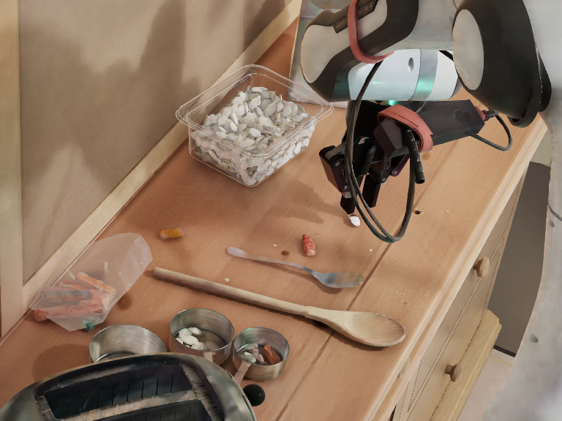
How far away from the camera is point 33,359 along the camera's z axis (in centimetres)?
175.7

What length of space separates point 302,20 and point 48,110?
1.740 ft

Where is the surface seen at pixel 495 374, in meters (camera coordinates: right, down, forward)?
(0.413, 0.316, 3.133)

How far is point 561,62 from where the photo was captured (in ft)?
4.363

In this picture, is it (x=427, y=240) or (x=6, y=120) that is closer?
(x=6, y=120)

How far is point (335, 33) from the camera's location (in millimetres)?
1683

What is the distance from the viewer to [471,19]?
4.416 ft

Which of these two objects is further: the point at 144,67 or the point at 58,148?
the point at 144,67

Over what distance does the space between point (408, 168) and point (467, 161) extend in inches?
3.43

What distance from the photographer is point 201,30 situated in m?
2.044

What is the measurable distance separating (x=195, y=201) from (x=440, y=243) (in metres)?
0.307

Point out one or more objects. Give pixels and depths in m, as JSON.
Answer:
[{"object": "metal spoon", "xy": [344, 281], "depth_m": 1.923}, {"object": "wooden spoon", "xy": [372, 334], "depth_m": 1.859}]

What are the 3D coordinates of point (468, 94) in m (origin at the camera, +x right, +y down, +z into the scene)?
(0.264, -0.163, 2.293)

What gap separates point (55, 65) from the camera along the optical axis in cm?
169.1

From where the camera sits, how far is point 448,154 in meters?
2.170

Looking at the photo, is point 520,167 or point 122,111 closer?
point 122,111

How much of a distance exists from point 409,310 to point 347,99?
298 mm

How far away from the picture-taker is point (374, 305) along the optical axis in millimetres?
1906
